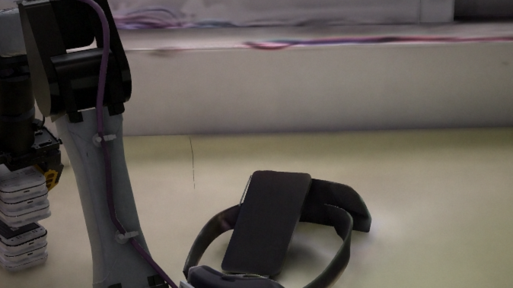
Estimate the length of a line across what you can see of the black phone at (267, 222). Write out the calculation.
True size ≈ 7.9 cm
Edge pixels: (239, 213), (295, 232)
Apparent size = √((295 − 239)² + (232 − 213)²) = 59 px
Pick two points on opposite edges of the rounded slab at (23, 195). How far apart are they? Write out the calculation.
True size ≈ 5.8 cm
Edge pixels: (0, 198), (47, 192)
Apparent size = √((47 − 0)² + (198 − 192)²) = 47 px
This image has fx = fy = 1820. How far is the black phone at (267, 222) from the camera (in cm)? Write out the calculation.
Distance from the camera = focal length × true size / apparent size = 1820 × 7.9 / 59 = 243.7 cm
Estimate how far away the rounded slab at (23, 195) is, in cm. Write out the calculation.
Distance from the camera = focal length × true size / apparent size = 1820 × 5.8 / 47 = 224.6 cm
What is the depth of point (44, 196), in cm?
223.8
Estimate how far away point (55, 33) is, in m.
1.900
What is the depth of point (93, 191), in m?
1.881
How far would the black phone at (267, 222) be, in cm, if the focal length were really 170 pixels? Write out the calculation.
Distance from the camera = focal length × true size / apparent size = 170 × 7.9 / 59 = 22.8 cm
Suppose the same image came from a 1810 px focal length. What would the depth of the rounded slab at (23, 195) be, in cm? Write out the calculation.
Distance from the camera = focal length × true size / apparent size = 1810 × 5.8 / 47 = 223.4 cm
